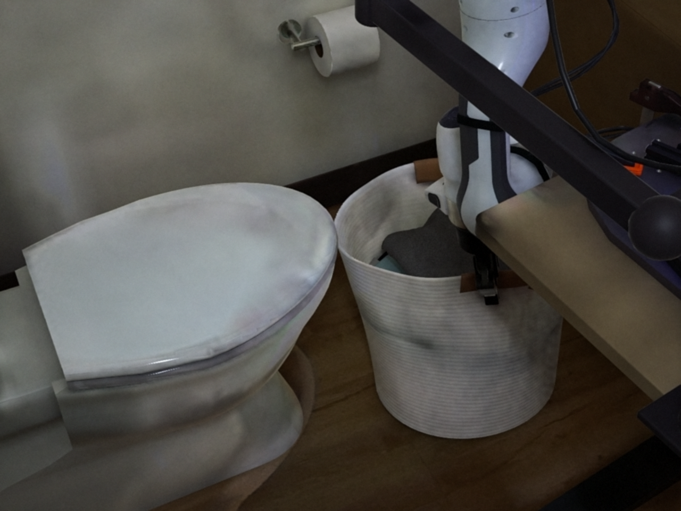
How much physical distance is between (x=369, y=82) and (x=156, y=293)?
813mm

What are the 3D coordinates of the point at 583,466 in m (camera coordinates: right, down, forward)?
(0.436, 0.379, 1.859)

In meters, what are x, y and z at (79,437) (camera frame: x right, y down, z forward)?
(-0.395, 0.275, 1.568)

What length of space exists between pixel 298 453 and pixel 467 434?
12.21 inches

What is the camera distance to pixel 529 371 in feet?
5.848

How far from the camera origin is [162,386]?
5.000ft

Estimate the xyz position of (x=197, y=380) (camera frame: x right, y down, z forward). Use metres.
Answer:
(-0.213, 0.186, 1.542)

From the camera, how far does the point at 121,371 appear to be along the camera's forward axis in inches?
58.38

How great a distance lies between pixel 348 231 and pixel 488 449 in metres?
0.474

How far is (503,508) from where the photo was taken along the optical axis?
1.802 meters

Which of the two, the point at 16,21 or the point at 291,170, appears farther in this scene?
the point at 291,170

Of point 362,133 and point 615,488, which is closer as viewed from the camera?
point 615,488

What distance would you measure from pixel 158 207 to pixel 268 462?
51.1 centimetres

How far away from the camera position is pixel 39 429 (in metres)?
1.673

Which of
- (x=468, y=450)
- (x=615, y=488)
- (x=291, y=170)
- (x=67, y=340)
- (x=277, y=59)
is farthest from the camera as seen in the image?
(x=291, y=170)

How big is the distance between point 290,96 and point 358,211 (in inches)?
13.97

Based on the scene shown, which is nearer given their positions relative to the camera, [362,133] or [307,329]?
[307,329]

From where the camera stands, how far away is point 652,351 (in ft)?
3.315

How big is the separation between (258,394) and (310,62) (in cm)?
69.7

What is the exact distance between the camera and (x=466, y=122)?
4.248ft

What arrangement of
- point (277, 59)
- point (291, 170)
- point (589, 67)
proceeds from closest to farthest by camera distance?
point (589, 67) < point (277, 59) < point (291, 170)

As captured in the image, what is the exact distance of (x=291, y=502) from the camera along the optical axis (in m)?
1.819

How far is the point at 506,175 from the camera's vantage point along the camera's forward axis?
1317mm
